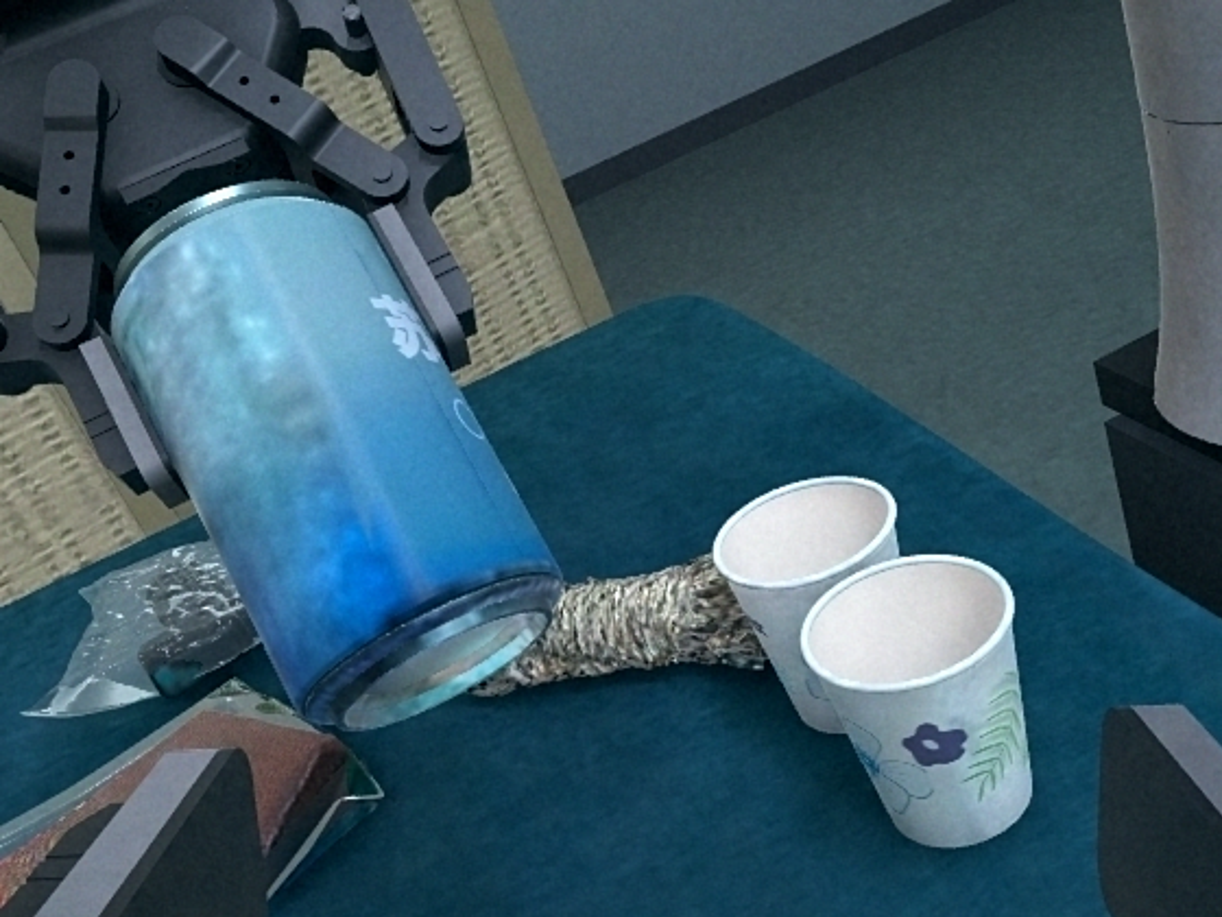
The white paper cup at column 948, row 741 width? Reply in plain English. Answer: The white paper cup at column 948, row 741 is approximately 6.3 cm in width.
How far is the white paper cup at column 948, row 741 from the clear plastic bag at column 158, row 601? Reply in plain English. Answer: The distance separating the white paper cup at column 948, row 741 and the clear plastic bag at column 158, row 601 is roughly 52.2 cm.
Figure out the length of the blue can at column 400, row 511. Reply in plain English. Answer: Physically, the blue can at column 400, row 511 is about 12.6 cm in length.
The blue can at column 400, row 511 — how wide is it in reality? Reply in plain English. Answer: The breadth of the blue can at column 400, row 511 is about 6.3 cm.
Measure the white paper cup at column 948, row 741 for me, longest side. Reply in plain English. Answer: Lengthwise, the white paper cup at column 948, row 741 comes in at around 10.1 cm.
